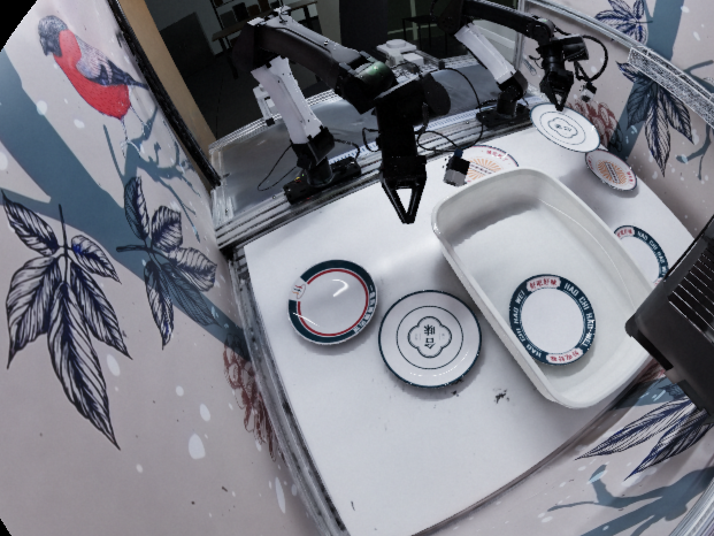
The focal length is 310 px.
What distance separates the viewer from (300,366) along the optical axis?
1.764ft

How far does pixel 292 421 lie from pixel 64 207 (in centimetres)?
50.2

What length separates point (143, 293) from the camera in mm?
312

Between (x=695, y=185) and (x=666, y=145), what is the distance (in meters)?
0.146

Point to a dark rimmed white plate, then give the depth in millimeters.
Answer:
(315,297), 601 millimeters

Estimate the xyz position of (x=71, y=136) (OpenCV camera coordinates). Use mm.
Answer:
(-334, -157, 226)

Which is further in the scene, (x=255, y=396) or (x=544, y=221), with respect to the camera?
(x=544, y=221)

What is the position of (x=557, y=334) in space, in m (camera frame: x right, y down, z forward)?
(0.357, 0.116, 0.460)

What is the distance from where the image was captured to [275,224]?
765 millimetres

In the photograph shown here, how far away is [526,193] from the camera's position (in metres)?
0.619

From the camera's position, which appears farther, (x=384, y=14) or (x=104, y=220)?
(x=384, y=14)

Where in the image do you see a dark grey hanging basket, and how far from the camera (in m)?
[713,372], 0.083 m

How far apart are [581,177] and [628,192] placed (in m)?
0.158

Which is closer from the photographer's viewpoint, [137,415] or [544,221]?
[137,415]

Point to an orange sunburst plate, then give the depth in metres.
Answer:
(620, 180), 0.615 metres

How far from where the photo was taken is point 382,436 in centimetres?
44.6

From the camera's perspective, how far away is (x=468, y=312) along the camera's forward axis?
512mm

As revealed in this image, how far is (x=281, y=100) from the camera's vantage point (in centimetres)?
54.7

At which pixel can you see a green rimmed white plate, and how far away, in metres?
(544,324), 0.474 metres

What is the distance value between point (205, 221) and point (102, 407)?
23.86 inches

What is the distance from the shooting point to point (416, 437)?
434mm
